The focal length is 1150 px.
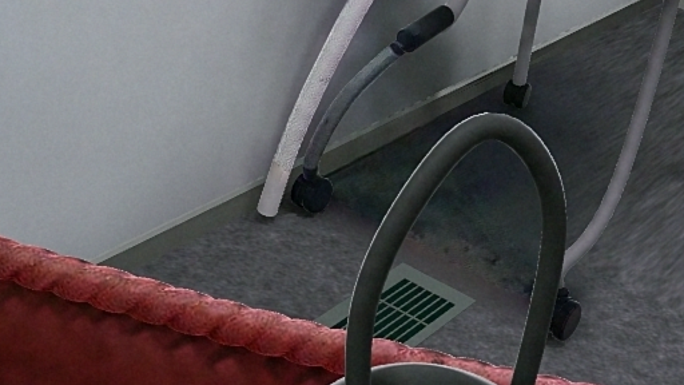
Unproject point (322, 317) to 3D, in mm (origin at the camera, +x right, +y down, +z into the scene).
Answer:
(-31, 202, 1868)

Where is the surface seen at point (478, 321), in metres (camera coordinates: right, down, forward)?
(0.227, 0.214, 1.901)

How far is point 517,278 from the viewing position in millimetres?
2022

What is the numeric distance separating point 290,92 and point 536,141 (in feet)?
6.695

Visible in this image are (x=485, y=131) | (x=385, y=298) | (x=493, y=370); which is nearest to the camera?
(x=485, y=131)

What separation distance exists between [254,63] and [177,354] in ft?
5.365

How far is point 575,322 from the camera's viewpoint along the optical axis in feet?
6.130

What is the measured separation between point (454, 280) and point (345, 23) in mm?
478

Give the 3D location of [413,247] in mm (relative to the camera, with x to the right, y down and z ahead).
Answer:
(129, 100, 2077)

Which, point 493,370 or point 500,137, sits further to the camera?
point 493,370

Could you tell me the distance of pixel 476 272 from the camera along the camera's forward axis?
79.85 inches

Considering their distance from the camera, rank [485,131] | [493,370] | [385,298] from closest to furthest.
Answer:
[485,131]
[493,370]
[385,298]

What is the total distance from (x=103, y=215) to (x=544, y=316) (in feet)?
5.929

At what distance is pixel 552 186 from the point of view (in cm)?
7.4

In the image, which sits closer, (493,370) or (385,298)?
(493,370)

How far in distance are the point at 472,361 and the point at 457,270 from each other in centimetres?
168.2

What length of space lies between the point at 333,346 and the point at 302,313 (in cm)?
152.7

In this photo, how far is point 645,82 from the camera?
1.910 meters

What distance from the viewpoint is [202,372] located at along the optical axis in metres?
0.378

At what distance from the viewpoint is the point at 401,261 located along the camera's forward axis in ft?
6.678

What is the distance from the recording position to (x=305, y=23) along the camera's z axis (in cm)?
205.6

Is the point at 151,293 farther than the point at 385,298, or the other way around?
the point at 385,298

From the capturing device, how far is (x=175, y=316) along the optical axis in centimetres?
37.0
